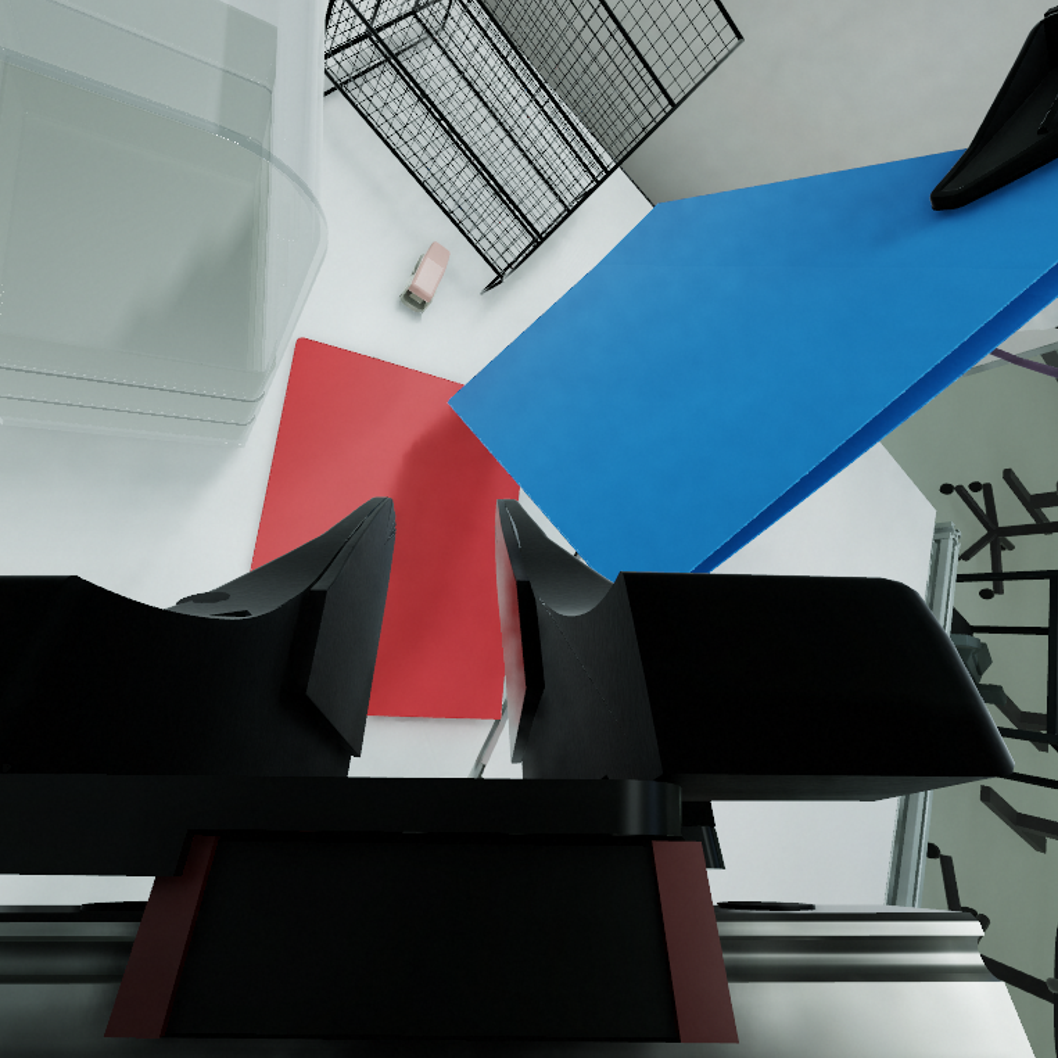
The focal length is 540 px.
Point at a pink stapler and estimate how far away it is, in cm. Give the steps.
Location: (426, 289)
Endpoints: (410, 309), (442, 246)
Size in the image = sqrt((442 - 410)^2 + (309 - 246)^2) = 71 px
True size: about 6.8 cm
Distance = focal length * true size / size in the image = 540 * 6.8 / 71 = 51.7 cm
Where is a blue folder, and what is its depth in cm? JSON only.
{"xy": [659, 369], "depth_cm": 27.3}
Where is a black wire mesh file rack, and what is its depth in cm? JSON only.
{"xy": [602, 180], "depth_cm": 49.6}
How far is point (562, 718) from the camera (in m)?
0.07
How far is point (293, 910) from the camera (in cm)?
2.7
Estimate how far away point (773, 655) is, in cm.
3.4
